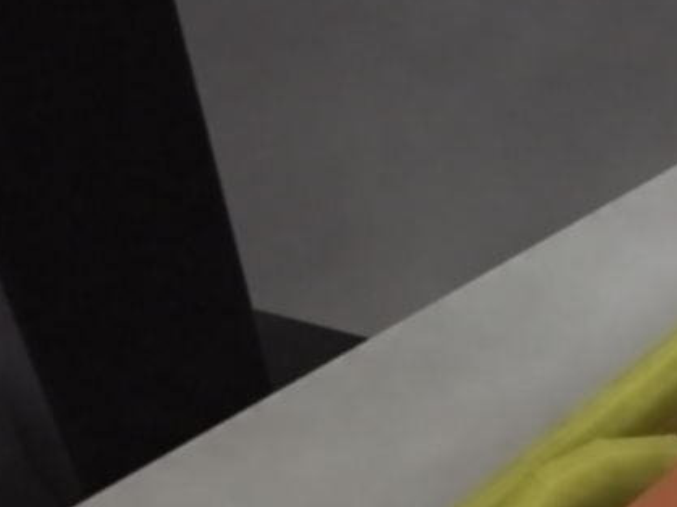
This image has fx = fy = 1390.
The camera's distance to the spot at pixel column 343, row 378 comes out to 442 millimetres.
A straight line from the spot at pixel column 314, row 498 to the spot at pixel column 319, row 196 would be 1493 millimetres long.
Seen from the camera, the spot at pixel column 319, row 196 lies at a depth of 1890 millimetres.
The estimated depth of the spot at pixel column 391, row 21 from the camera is 2241 millimetres.
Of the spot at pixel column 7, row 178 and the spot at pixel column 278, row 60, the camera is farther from the spot at pixel column 278, row 60.
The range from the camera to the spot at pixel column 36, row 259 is 854 millimetres.
